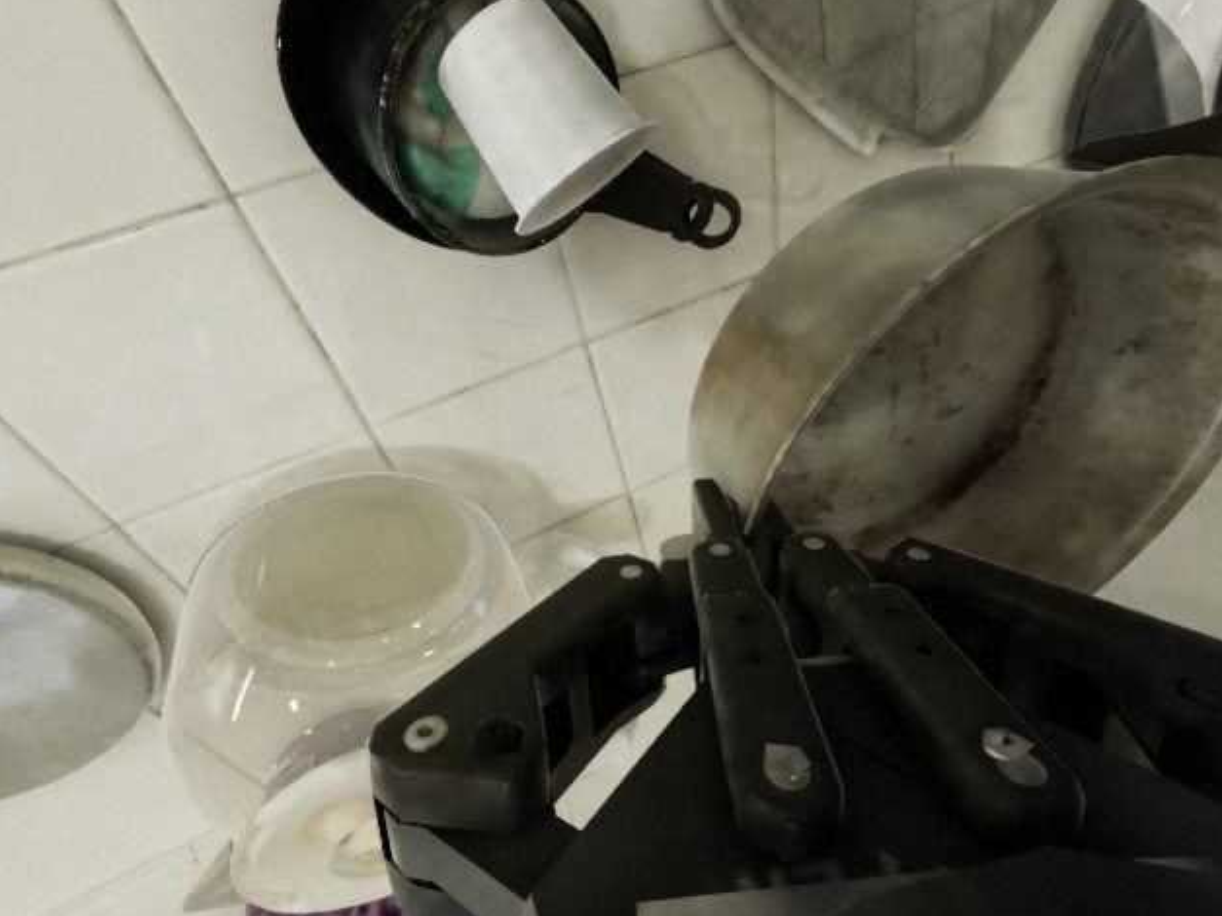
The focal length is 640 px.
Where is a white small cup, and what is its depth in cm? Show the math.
Pixel: (521, 125)
Edge pixels: (481, 155), (588, 56)
Size in the image = √((588 - 481)² + (155 - 56)²) = 146 px
Actual size ≈ 3.8 cm
Depth = focal length × actual size / size in the image = 640 × 3.8 / 146 = 16.7 cm
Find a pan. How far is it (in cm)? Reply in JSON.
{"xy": [1049, 375], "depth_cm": 22.8}
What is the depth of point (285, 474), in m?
0.297
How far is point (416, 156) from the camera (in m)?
0.188
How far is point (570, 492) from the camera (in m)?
0.375
